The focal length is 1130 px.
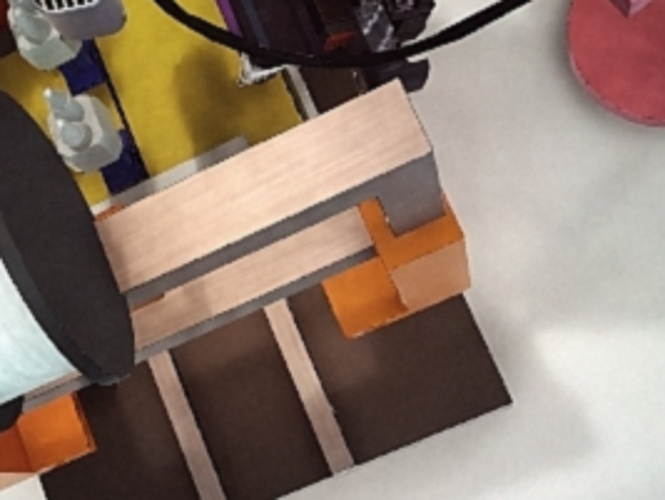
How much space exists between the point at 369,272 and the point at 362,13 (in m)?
0.10

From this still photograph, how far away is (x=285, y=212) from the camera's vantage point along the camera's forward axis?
0.27m

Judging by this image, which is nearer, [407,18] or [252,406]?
[407,18]

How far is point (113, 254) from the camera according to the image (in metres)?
0.27

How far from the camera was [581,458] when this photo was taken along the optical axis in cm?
47.8

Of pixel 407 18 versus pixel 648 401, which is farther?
pixel 648 401

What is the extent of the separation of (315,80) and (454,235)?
0.593ft

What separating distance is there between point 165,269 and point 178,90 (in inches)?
8.63

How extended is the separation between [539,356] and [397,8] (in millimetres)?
194

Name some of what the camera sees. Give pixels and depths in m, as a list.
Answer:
- toy printer (260, 274): 0.340 m

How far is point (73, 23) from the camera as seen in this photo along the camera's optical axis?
326 mm

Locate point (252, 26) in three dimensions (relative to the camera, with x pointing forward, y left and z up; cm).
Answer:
(35.3, 2.5, 6.9)

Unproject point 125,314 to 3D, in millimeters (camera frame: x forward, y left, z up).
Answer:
(264, 49, -15)

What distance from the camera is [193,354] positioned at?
474 mm

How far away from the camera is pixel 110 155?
1.410 feet

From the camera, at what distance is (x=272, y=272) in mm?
339

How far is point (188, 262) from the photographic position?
268mm
